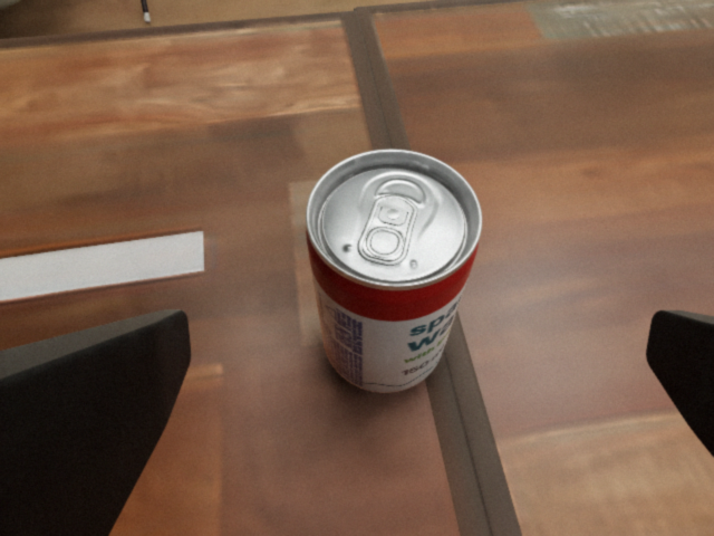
### Can you tell how far pixel (460,362) is from the camera?
approximately 21.1 cm

### From pixel (493,208), how far is pixel (674,487)?
approximately 14.5 cm

### Measure how far pixel (460,362) and pixel (290,199) are from each other.
approximately 12.3 cm

### How far into the scene is pixel (493,208), counting from the camera?
approximately 25.9 cm

### Camera distance of pixel (513,239)?
approximately 24.8 cm

### Using depth, how far is pixel (218,162) from pixel (513,239)?
approximately 16.7 cm

### camera to pixel (290,199) distance pls
approximately 26.2 cm

